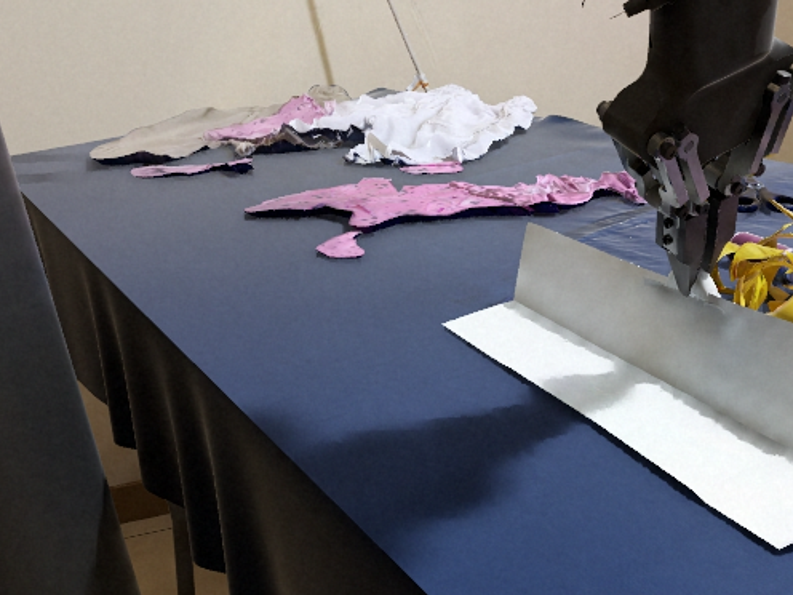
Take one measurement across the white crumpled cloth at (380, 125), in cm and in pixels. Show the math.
True size ≈ 28.2 cm
Edge pixels: (281, 125), (529, 125)
Apparent size = 529 - 281 = 248 px
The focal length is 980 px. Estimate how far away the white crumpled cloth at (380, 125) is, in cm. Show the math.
Distance = focal length · true size / apparent size = 980 · 28.2 / 248 = 111.4 cm
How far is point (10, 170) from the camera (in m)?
0.596
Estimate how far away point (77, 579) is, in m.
0.664
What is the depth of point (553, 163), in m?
0.980
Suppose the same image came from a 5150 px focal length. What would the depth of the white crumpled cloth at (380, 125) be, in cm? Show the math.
Distance = focal length · true size / apparent size = 5150 · 28.2 / 248 = 585.6 cm
